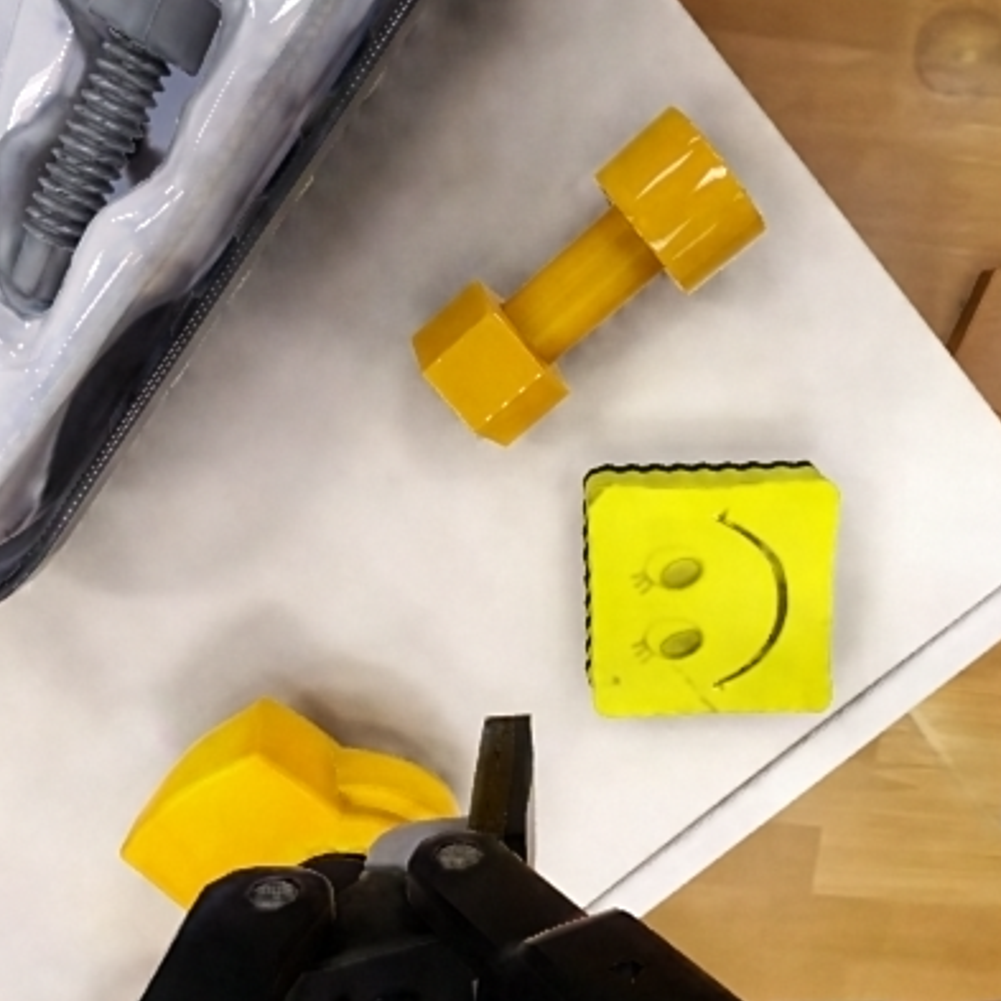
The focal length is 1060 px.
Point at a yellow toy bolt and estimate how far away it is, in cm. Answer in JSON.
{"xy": [459, 347], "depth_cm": 19.7}
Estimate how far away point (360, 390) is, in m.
0.225
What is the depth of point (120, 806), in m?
0.247
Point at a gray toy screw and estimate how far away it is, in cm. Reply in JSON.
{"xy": [166, 6], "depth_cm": 15.1}
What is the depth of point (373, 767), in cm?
22.5
